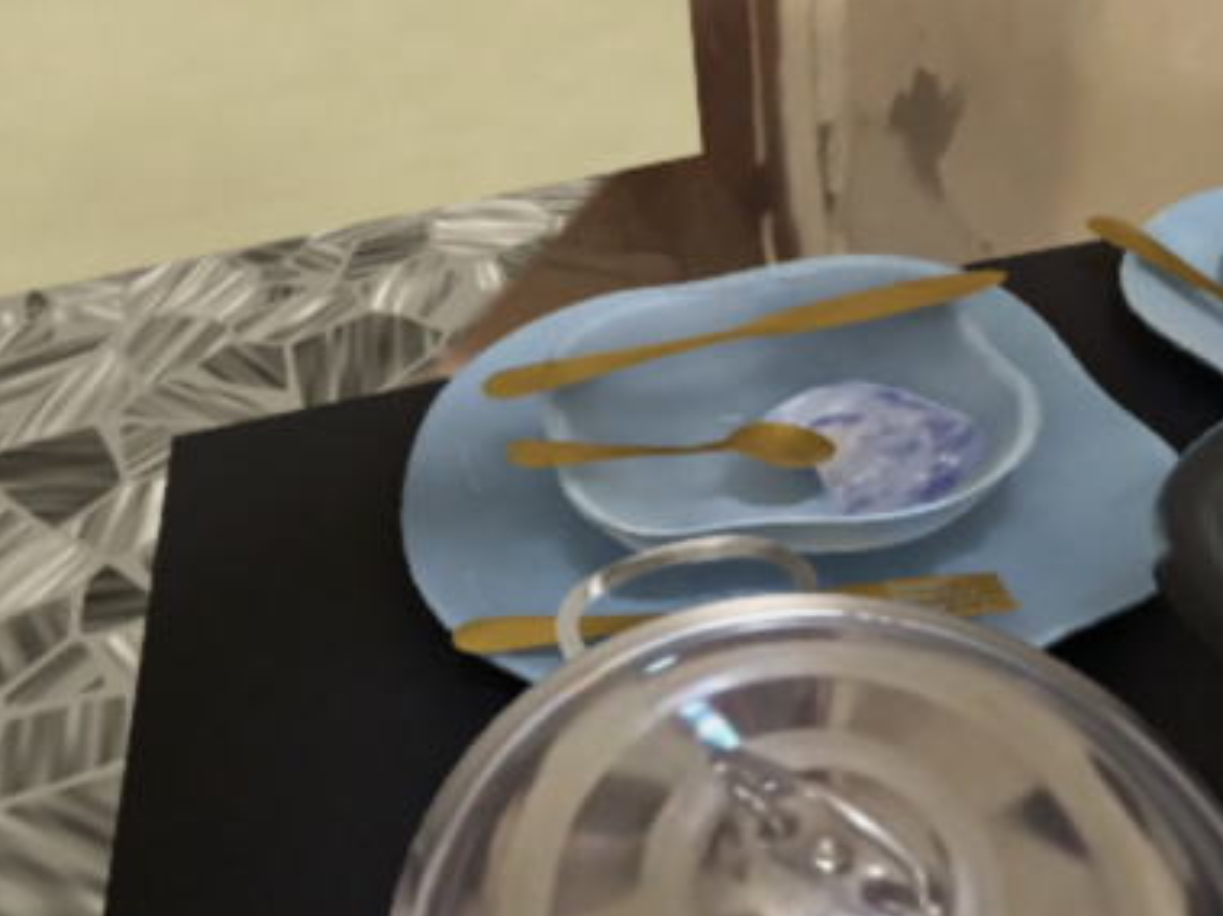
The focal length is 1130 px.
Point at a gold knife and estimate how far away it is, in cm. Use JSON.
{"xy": [827, 311], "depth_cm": 44.0}
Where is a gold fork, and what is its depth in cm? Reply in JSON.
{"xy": [966, 585], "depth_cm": 36.1}
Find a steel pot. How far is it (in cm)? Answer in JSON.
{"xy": [805, 585], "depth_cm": 31.4}
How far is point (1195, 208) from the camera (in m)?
0.541
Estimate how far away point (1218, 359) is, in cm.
44.1
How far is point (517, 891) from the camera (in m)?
0.234
